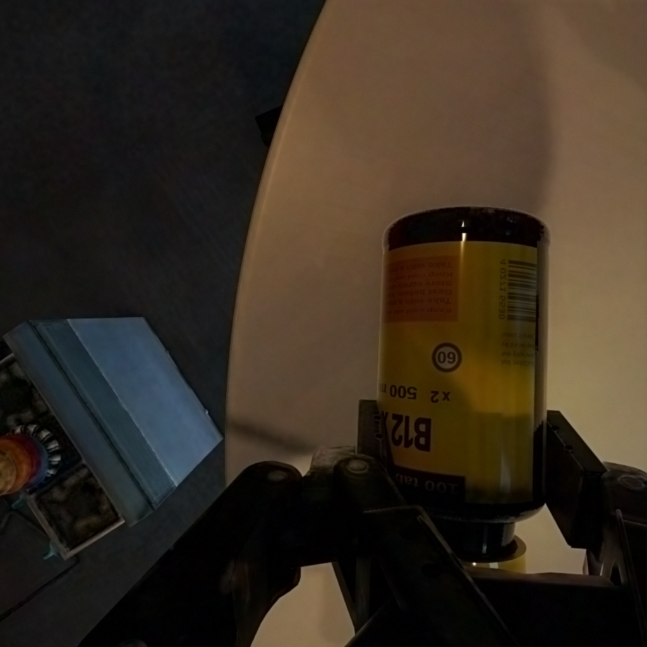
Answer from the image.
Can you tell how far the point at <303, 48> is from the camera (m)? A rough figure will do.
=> About 1.3 m from the camera.
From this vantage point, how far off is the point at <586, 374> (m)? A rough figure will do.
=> Close to 0.2 m.
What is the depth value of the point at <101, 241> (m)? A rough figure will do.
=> It's 1.3 m away.
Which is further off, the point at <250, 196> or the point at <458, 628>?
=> It's the point at <250, 196>.
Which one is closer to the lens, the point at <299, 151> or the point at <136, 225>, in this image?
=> The closer one is the point at <299, 151>.
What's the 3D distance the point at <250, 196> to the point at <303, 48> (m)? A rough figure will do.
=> About 0.4 m, straight-line.
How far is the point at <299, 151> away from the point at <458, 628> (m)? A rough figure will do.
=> Around 0.2 m, point to point.
